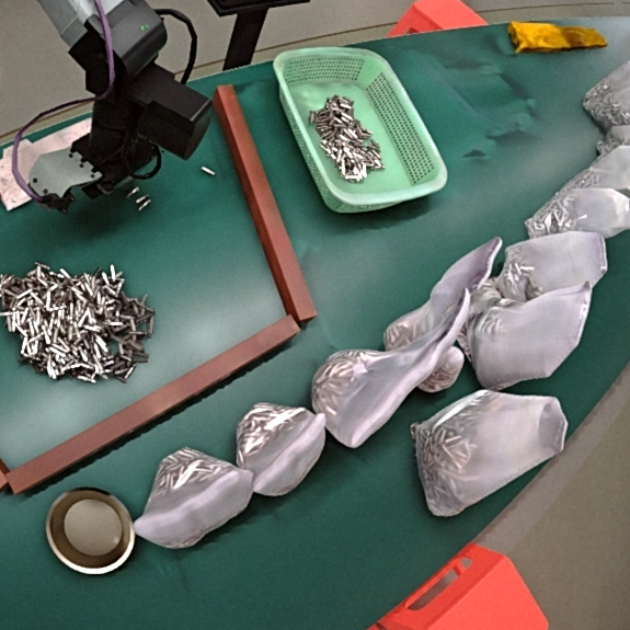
What's the distance from my viewpoint to the filled clear bag located at 473,454?
1) 2077 millimetres
2) 3946 millimetres
3) 575 millimetres
4) 1093 millimetres
3
From the viewpoint of this shot, is the reddish-brown bar located at 232,119 under 1400 millimetres away?
1) No
2) Yes
2
depth of the green plastic basket located at 359,198
1) 228 millimetres
2) 669 millimetres
3) 390 millimetres
4) 1145 millimetres
2
How far into the scene is pixel 261,556, counting from the camera?
1) 264 millimetres
2) 558 millimetres
2
Estimate the distance from the camera to pixel 263,457.
1) 499 millimetres
2) 316 millimetres
1
Which is nearer to us in this shot, pixel 340,517 or pixel 523,547?
1) pixel 340,517
2) pixel 523,547
1
